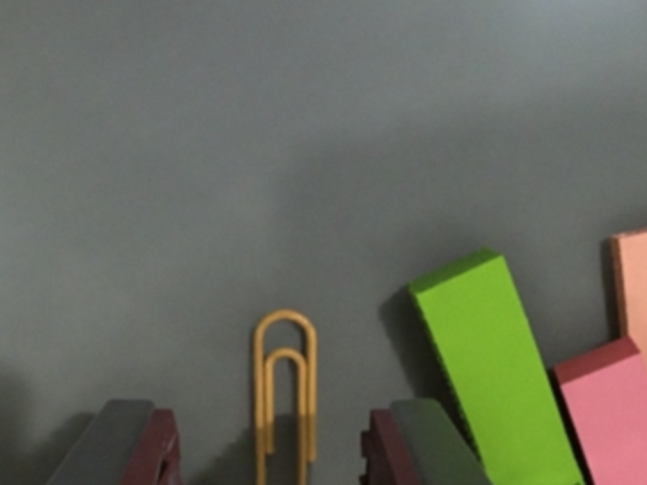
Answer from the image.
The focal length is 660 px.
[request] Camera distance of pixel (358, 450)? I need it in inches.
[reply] 3.7 in
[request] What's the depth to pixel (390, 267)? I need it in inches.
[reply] 3.6 in
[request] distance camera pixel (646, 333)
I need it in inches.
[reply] 3.6 in
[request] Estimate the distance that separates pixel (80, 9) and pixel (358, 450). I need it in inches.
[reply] 2.9 in
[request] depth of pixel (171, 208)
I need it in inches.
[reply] 3.5 in
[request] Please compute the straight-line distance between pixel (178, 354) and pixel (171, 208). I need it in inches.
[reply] 0.8 in
